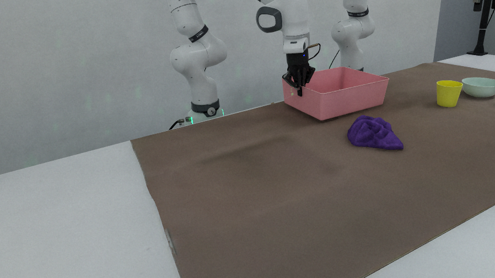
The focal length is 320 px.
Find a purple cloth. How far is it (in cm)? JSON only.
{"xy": [363, 130], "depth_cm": 93.3}
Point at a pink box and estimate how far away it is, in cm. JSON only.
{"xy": [357, 95], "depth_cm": 112.3}
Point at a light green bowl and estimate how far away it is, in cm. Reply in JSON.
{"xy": [482, 85], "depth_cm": 124.1}
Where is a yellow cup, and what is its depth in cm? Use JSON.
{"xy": [446, 94], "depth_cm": 111.9}
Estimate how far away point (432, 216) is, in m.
0.644
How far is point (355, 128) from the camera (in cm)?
95.7
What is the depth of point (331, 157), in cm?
89.0
